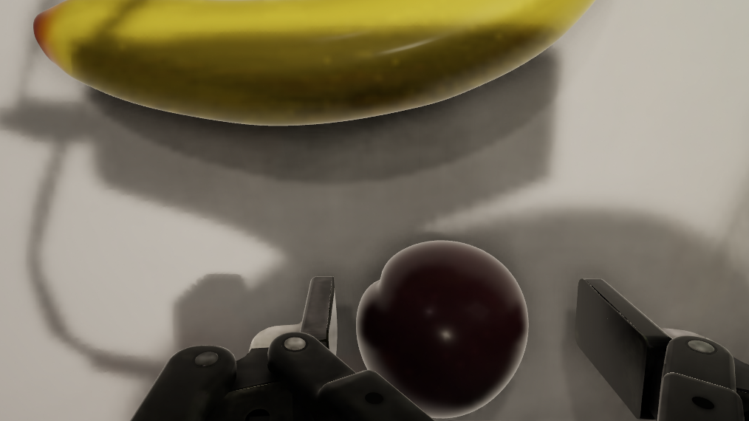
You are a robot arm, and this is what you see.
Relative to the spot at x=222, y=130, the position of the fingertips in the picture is lower.
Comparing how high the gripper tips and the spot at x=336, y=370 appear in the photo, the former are higher.
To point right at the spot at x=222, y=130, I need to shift 8cm to the left and 5cm up.
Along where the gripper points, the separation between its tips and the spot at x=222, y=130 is 1cm.
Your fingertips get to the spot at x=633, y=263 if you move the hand 7cm to the right, 1cm up and 1cm forward.
